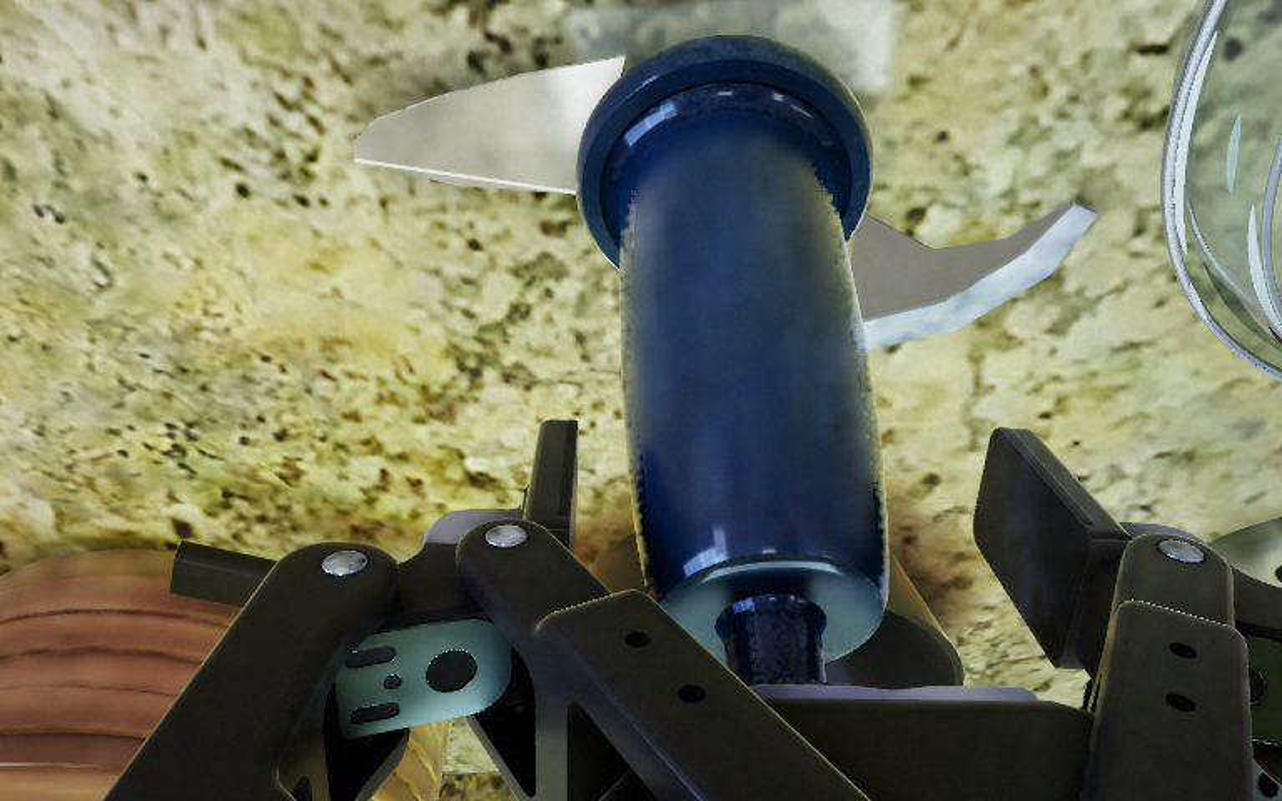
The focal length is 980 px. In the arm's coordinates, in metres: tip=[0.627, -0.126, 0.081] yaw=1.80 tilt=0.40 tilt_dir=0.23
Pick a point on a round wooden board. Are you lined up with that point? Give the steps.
Round wooden board: at (104, 629)
Where the gripper would land: (739, 176)
Gap right in the picture ~ -0.186 m
Gap up in the picture ~ -0.157 m
Picture right, in the arm's axes = (cos(yaw), sin(yaw)) = (cos(1.80), sin(1.80)) = (-0.227, 0.974)
Picture up, in the arm's axes = (-sin(yaw), cos(yaw)) = (-0.974, -0.227)
Move = gap right * picture right + gap up * picture up = -0.186 * (-0.227, 0.974) + (-0.157) * (-0.974, -0.227) = (0.195, -0.146) m
Target = tip + move = (0.627, -0.126) + (0.195, -0.146) = (0.822, -0.272) m
Distance to move = sqrt(0.195**2 + (-0.146)**2) = 0.244 m
Lined up (within 0.02 m)? 0.244 >= 0.02, so no
